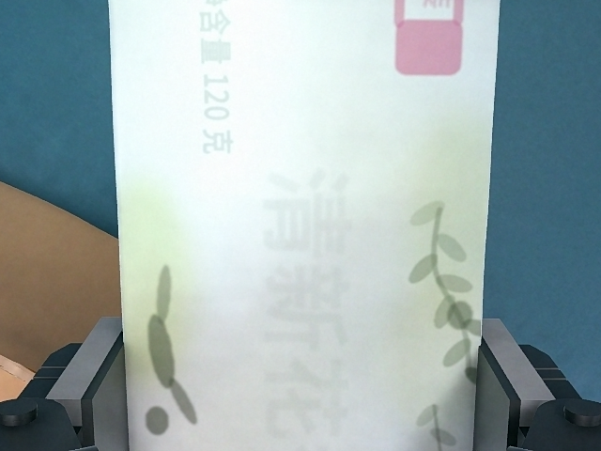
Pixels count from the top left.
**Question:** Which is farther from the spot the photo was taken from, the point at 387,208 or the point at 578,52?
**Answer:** point at 578,52

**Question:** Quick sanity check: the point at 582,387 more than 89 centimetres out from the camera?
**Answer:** No.

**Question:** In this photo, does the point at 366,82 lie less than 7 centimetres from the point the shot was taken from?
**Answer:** No.

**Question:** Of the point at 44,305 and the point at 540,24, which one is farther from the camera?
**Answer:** point at 540,24

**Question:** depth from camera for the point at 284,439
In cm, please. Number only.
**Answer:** 14.2

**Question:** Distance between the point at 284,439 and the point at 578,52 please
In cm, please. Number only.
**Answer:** 30.1

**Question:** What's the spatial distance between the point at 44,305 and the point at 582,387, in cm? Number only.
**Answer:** 26.9

